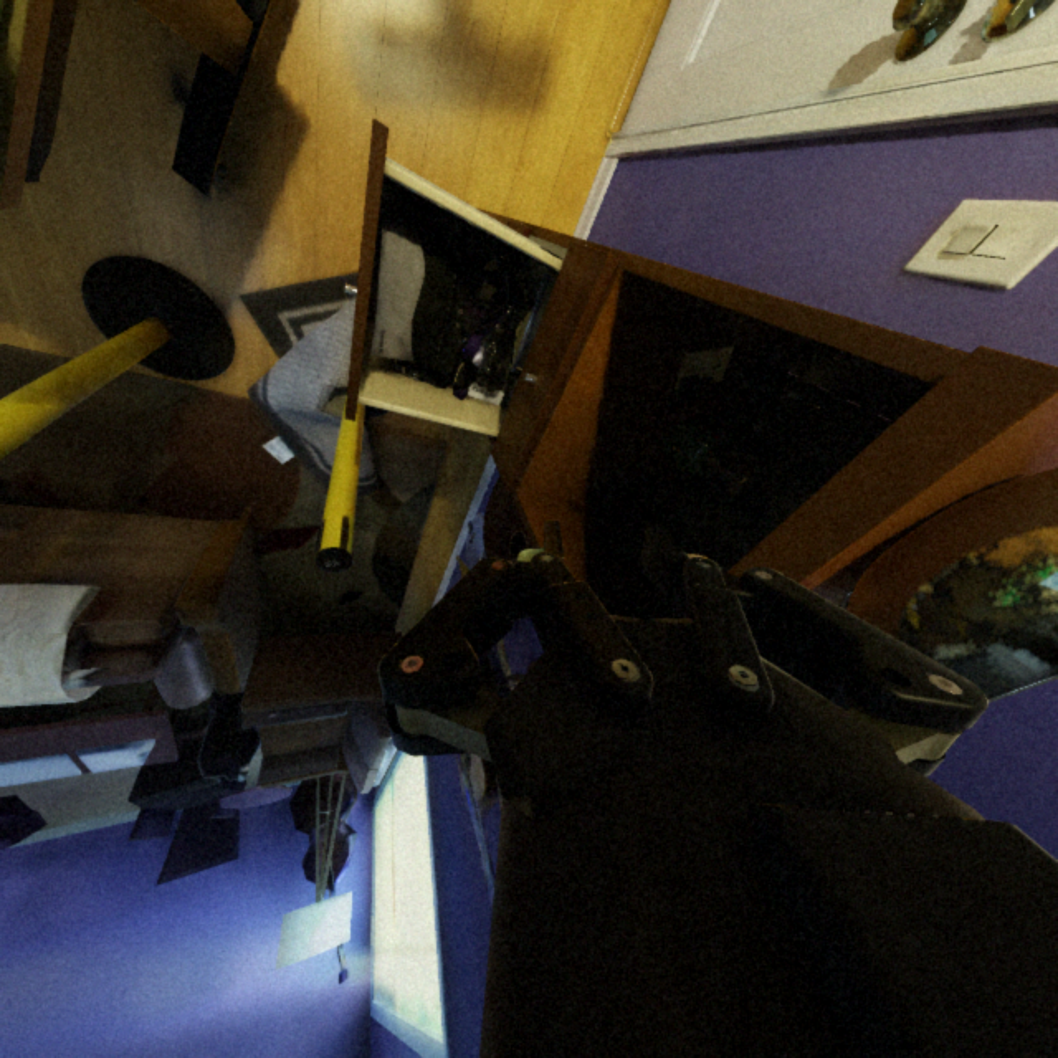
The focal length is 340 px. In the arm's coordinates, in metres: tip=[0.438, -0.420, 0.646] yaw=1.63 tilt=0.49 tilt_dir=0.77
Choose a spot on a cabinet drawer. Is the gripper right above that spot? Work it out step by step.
Cabinet drawer: pixel (581, 298)
Where the gripper would land: (446, 288)
Gap right in the image ≈ 0.148 m
Gap up in the image ≈ 0.021 m (as if seen from straight overhead; perspective puts the point's pixel below the landing spot)
Image right, in the arm's axes = (cos(yaw), sin(yaw)) = (cos(1.63), sin(1.63)) = (-0.059, 0.998)
Image up, in the arm's axes = (-sin(yaw), cos(yaw)) = (-0.998, -0.059)
Move = gap right · image right + gap up · image up = 0.148 · (-0.059, 0.998) + 0.021 · (-0.998, -0.059) = (-0.030, 0.146) m
Goal = tip + move = (0.438, -0.420) + (-0.030, 0.146) = (0.408, -0.274) m
Length of the move = √((-0.030)² + 0.146²) = 0.149 m
Lined up (within 0.02 m)? 0.149 ≥ 0.02, so no
